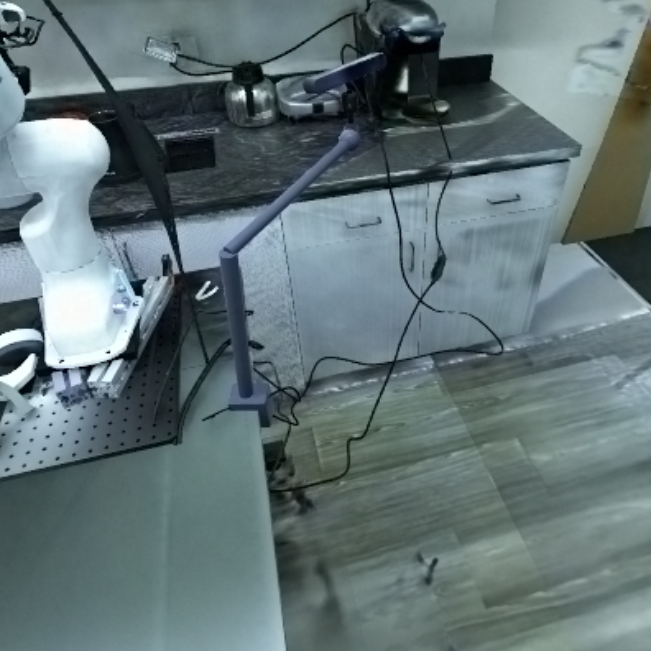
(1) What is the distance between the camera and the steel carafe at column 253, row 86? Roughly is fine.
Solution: Approx. 154 centimetres
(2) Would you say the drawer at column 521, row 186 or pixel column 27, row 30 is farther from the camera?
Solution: The drawer at column 521, row 186
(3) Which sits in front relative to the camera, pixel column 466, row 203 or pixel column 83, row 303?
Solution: Pixel column 83, row 303
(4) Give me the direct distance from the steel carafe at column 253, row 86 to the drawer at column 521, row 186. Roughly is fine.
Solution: Approx. 87 centimetres
